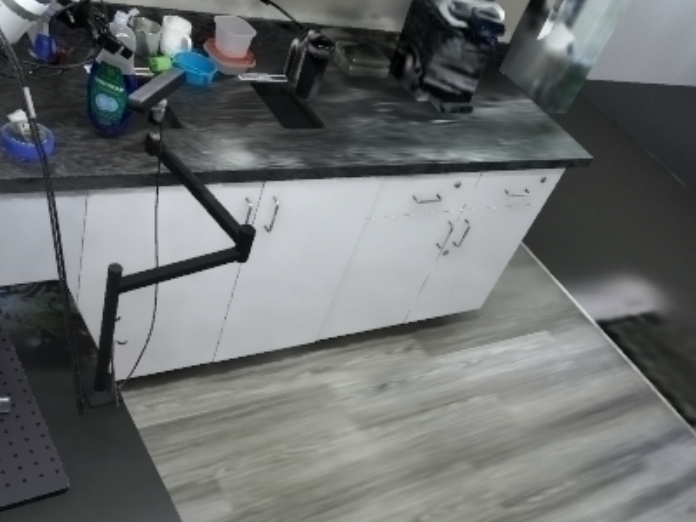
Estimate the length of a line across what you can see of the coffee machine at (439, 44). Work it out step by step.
True span ≈ 30.6 cm
Edges: (402, 32), (486, 61)
Span in the image = √((486 − 402)² + (61 − 32)²) = 89 px
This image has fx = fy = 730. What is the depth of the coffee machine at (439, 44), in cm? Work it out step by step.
Distance = focal length × true span / span in the image = 730 × 30.6 / 89 = 251.0 cm
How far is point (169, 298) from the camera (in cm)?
209.6
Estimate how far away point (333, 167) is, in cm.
203.3
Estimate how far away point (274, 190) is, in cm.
198.7
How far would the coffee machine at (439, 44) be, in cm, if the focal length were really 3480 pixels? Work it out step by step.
Distance = focal length × true span / span in the image = 3480 × 30.6 / 89 = 1196.5 cm
